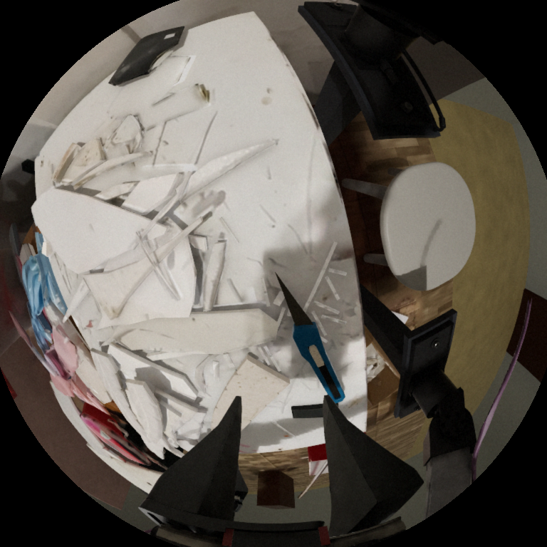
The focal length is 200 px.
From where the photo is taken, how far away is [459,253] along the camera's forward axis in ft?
1.040

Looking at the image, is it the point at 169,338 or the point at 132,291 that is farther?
the point at 169,338

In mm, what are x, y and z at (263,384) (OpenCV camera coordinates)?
(-12, 135, 217)

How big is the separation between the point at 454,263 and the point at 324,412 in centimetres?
45.8

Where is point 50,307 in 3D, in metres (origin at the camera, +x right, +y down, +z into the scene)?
(-0.441, 0.067, 0.208)

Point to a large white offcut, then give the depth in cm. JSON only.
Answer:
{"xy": [80, 219], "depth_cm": 14.6}

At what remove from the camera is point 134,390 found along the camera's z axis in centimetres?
18.5

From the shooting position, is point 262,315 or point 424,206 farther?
point 424,206

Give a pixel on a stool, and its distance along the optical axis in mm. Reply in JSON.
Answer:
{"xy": [420, 218], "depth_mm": 299}

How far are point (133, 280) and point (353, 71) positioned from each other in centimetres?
31.1

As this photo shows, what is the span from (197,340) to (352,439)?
0.177 metres

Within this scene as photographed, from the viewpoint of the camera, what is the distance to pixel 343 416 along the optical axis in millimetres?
80

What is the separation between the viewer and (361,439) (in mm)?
61

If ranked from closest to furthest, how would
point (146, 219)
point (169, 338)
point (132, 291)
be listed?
1. point (146, 219)
2. point (132, 291)
3. point (169, 338)

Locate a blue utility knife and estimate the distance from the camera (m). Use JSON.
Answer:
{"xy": [308, 337], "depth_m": 0.189}

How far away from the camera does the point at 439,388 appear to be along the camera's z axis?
17.6 centimetres

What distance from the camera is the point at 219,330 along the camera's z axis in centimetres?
19.0

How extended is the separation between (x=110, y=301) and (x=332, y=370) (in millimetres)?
272

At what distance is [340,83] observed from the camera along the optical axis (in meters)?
0.168

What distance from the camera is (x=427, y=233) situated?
0.307 meters
